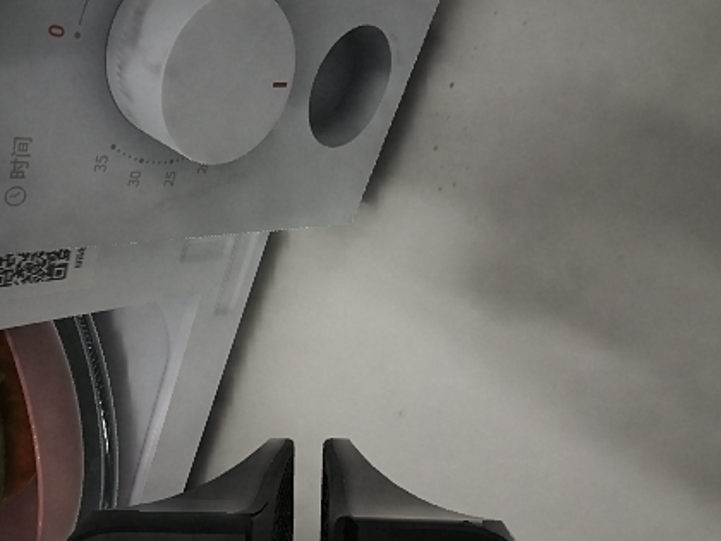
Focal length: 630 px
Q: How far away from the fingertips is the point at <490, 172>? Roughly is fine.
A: About 13 centimeters.
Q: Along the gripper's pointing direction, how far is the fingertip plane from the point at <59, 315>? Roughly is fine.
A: About 6 centimeters.
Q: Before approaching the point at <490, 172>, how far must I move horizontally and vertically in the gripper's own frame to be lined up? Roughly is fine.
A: Right: 6 centimeters, then up: 7 centimeters.
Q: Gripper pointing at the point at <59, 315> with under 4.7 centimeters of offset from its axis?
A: No.
